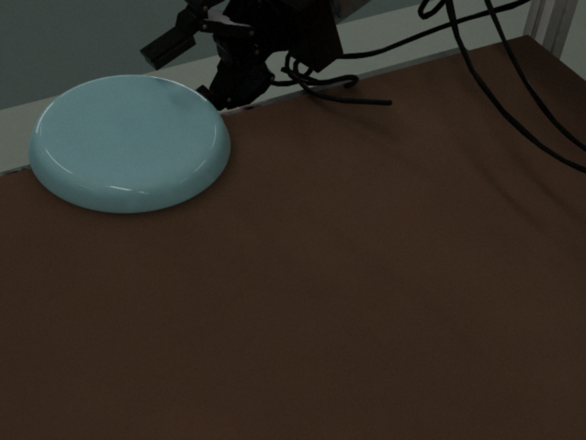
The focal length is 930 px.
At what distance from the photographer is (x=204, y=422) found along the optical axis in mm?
649

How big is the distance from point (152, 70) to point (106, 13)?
0.912ft

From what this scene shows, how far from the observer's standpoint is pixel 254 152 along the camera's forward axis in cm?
86.2

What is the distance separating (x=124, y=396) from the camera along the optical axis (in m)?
0.660

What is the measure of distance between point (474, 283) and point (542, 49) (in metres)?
0.373

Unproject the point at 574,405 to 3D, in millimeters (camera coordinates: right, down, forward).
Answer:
(207, 136, 680)

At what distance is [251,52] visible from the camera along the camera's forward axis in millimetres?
919

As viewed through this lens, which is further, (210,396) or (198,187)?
(198,187)

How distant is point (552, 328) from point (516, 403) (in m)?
0.083

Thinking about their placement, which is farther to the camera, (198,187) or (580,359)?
(198,187)

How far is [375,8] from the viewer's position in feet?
8.119

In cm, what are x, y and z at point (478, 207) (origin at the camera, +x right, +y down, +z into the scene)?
(16.6, -1.1, 82.8)

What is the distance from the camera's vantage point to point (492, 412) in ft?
2.200

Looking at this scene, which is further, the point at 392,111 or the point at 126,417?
the point at 392,111

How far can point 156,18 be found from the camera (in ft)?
7.770

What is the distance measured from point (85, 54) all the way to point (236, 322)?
1658 millimetres

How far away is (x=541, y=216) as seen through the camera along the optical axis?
82.5 centimetres

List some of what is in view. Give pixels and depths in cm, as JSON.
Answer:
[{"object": "light blue plate", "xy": [173, 150], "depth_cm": 82.0}]
